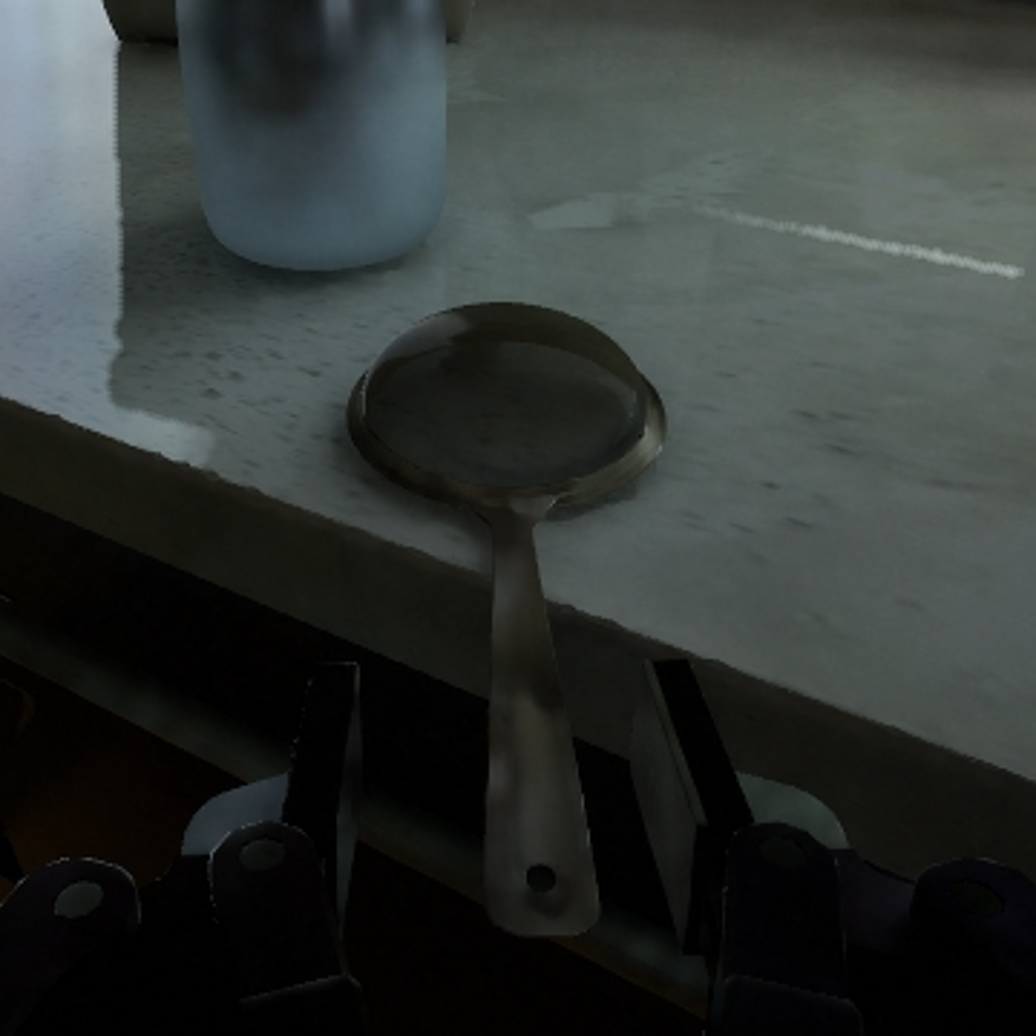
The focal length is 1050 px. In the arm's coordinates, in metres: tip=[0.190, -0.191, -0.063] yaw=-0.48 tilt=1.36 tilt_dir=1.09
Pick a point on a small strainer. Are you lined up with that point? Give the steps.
Small strainer: at (559, 441)
Spot straight below the gripper: (493, 794)
Error right in the picture ≈ 0.018 m
Error up in the picture ≈ 0.083 m
Picture right, in the arm's axes = (cos(yaw), sin(yaw)) = (cos(-0.48), sin(-0.48)) = (0.887, -0.462)
Picture up, in the arm's axes = (-sin(yaw), cos(yaw)) = (0.462, 0.887)
Move = error right × picture right + error up × picture up = 0.018 × (0.887, -0.462) + 0.083 × (0.462, 0.887) = (0.054, 0.065) m
New position = tip + move = (0.190, -0.191) + (0.054, 0.065) = (0.244, -0.126) m
Distance to move = √(0.054² + 0.065²) = 0.085 m
Lined up (within 0.02 m)? 0.085 ≥ 0.02, so no
